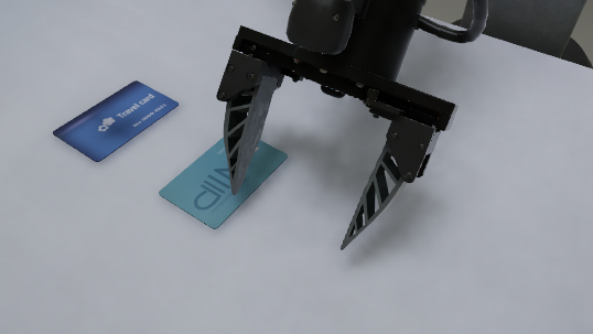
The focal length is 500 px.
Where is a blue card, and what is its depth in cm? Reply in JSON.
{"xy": [106, 130], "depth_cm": 39.9}
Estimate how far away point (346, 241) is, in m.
0.298
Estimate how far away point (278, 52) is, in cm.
31.1
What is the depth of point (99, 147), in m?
0.385
